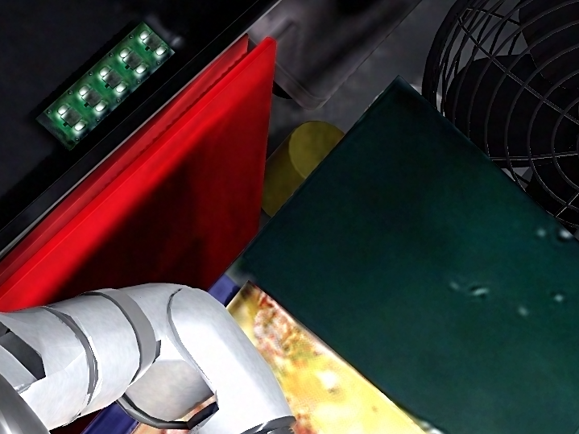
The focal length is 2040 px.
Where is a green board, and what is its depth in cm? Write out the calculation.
Position in the image: (94, 84)
Edges: (89, 69), (121, 103)
Size in the image = √((121 - 89)² + (103 - 69)²) = 47 px
True size ≈ 4.1 cm
Depth = focal length × true size / size in the image = 2040 × 4.1 / 47 = 178.0 cm
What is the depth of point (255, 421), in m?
1.183
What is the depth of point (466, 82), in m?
1.903
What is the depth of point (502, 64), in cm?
189.3
